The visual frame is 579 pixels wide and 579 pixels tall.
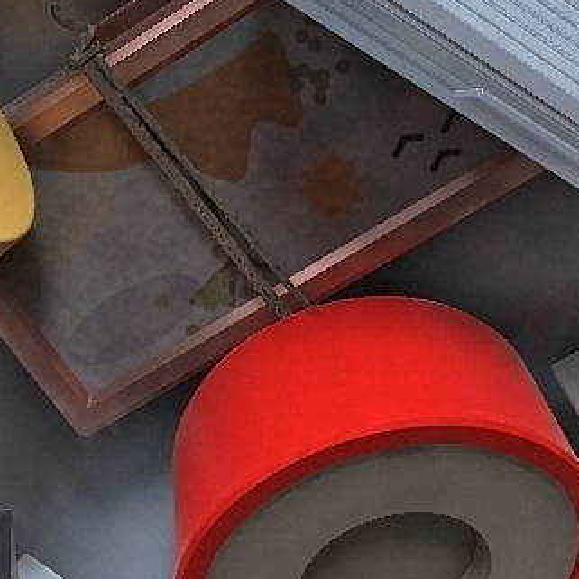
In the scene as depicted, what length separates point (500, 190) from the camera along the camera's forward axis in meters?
0.107

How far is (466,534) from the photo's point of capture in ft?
0.360

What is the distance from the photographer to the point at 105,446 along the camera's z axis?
0.138 metres

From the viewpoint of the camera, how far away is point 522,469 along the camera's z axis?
0.100 meters

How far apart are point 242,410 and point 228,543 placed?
0.048 feet

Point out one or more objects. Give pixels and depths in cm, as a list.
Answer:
- red cylinder [426,477]: 9.8 cm

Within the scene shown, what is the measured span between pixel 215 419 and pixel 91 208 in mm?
30

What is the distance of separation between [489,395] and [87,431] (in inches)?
2.13

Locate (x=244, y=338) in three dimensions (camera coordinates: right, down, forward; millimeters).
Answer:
(-6, 6, 115)

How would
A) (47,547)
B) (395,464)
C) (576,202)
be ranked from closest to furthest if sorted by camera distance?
(395,464) → (576,202) → (47,547)

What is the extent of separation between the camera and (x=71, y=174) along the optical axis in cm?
10.9

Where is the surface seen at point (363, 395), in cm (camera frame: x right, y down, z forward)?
(0.8, 1.2, 9.6)

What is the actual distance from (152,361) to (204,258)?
0.016 meters

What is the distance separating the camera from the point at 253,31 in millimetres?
102

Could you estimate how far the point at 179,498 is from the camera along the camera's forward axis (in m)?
0.109

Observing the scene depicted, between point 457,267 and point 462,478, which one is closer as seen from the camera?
point 462,478

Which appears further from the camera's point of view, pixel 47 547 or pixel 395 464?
pixel 47 547

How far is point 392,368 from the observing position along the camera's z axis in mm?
100
